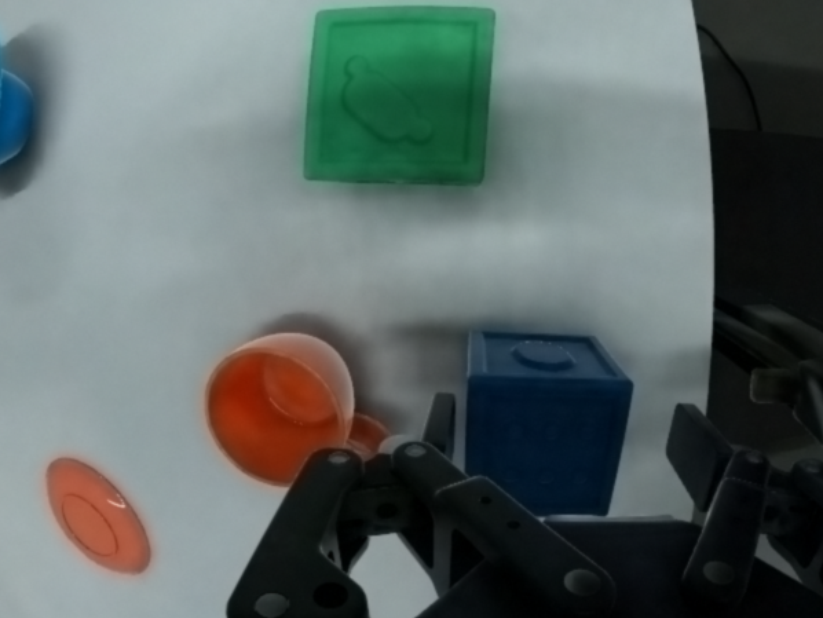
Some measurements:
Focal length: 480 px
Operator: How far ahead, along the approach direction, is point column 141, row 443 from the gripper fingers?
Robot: about 3.1 cm
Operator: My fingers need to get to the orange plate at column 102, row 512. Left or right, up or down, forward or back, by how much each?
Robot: left: 26.8 cm / down: 9.2 cm / forward: 2.0 cm
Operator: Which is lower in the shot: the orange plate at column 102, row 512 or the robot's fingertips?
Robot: the orange plate at column 102, row 512
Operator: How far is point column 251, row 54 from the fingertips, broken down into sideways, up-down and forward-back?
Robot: left: 12.6 cm / up: 14.2 cm / forward: 3.5 cm
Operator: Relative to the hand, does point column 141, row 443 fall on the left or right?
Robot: left
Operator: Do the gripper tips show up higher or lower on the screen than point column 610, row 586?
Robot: higher
